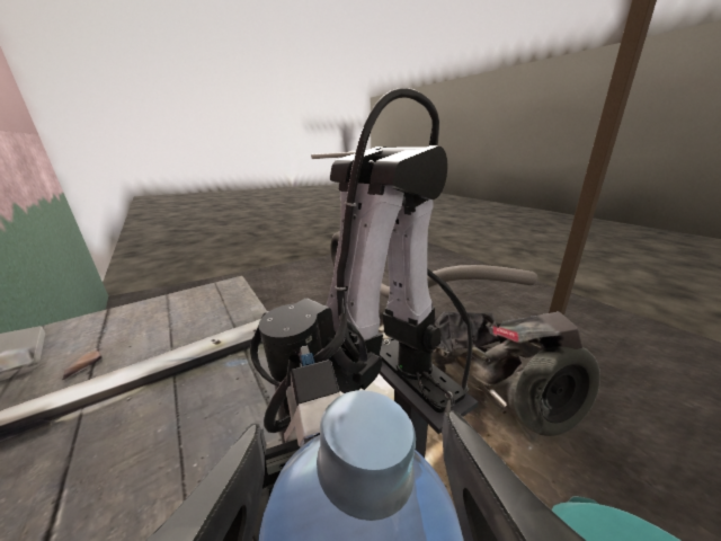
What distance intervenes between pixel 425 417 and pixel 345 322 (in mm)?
326

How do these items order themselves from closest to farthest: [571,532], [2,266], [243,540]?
[571,532] → [243,540] → [2,266]

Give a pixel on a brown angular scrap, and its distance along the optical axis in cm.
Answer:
[88, 360], 63.0 cm

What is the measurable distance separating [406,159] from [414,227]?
108mm

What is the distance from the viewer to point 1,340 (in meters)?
0.68

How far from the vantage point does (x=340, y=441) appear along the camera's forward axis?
0.290 ft

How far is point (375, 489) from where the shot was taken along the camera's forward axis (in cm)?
8.4

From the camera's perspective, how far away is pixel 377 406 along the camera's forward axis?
10.1 cm

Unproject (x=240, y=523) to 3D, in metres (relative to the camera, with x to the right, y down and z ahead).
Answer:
(-0.032, 0.067, 0.078)

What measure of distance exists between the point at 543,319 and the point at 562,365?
0.548 ft

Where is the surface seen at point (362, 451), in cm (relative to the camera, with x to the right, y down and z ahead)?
(0.0, 5.3, 8.6)

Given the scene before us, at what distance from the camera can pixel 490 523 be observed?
0.06 meters

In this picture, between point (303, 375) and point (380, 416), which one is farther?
point (303, 375)

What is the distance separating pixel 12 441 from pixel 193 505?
69.1cm

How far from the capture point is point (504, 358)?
3.919 ft

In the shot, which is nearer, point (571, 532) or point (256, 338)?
point (571, 532)

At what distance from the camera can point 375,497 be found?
0.282ft

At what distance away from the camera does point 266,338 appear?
0.900 feet
